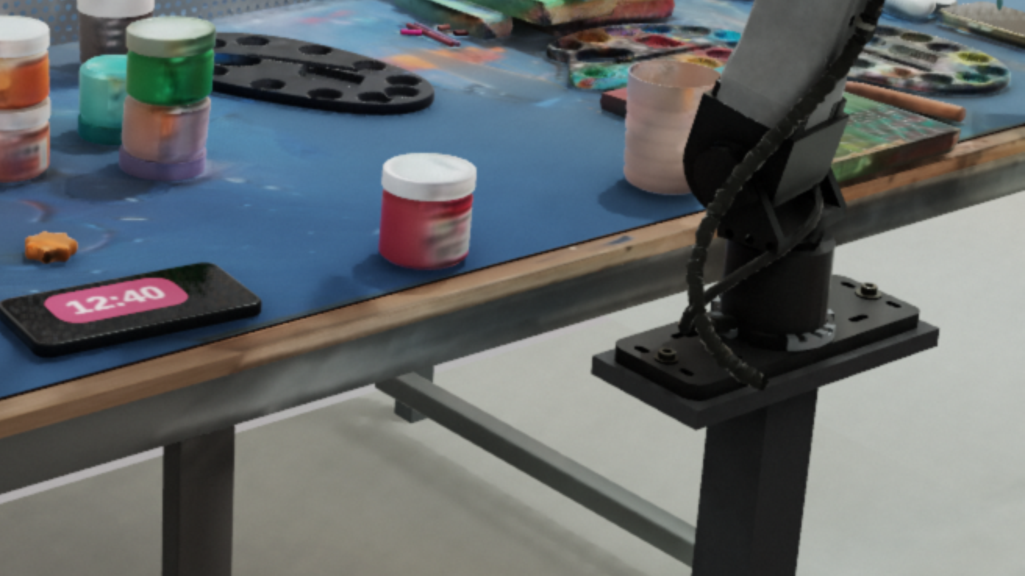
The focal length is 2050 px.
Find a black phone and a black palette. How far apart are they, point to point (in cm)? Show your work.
Black phone: at (64, 327), depth ≈ 121.0 cm
Black palette: at (319, 89), depth ≈ 165.5 cm
Offset across the image ≈ 22.0 cm
Depth offset = 165.5 − 121.0 = 44.5 cm
Straight-line distance = √(offset across the image² + depth offset²) = √(22.0² + 44.5²) = 49.6 cm
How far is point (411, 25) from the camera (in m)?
1.85
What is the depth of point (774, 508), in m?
1.24
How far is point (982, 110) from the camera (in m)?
1.67
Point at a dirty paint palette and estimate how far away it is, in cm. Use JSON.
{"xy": [963, 63], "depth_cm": 175.9}
